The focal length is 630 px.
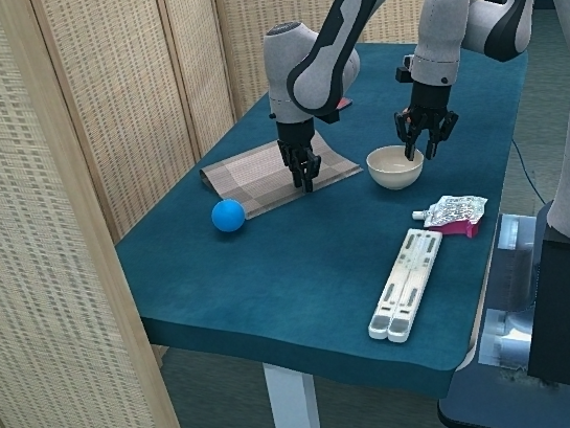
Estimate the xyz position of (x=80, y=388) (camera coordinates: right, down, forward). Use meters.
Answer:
(-0.380, 0.325, 1.199)

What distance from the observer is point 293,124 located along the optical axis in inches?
48.52

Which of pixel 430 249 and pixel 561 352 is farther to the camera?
pixel 561 352

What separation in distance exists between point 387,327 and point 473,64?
3.831ft

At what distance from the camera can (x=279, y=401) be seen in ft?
4.103

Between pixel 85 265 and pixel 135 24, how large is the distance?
3.119 feet

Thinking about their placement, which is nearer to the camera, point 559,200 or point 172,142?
point 559,200

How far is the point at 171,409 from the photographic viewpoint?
1.132 metres

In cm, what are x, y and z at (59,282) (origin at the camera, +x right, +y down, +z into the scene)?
(-36.2, 10.9, 103.8)

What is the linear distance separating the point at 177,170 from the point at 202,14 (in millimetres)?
590

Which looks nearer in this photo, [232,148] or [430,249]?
[430,249]

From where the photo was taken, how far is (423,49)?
118.0 cm

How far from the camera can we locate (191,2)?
209.6 cm

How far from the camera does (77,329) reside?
3.585 ft

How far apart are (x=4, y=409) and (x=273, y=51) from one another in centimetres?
92.5

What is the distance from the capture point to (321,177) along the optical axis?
54.62 inches

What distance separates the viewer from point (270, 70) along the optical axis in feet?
3.880
